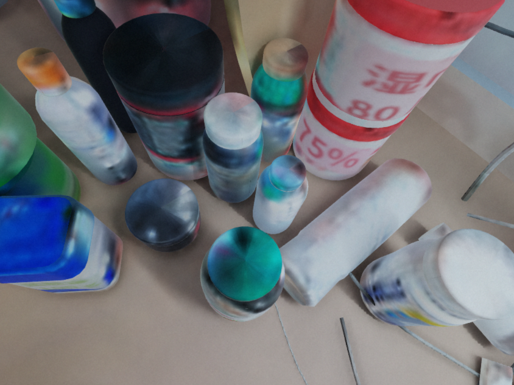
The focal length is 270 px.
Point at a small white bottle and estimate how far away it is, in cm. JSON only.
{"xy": [70, 120], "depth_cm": 19.6}
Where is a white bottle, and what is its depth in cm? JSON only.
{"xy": [388, 281], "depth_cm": 20.7}
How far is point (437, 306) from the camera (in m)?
0.172
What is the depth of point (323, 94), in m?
0.223
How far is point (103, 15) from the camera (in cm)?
21.4
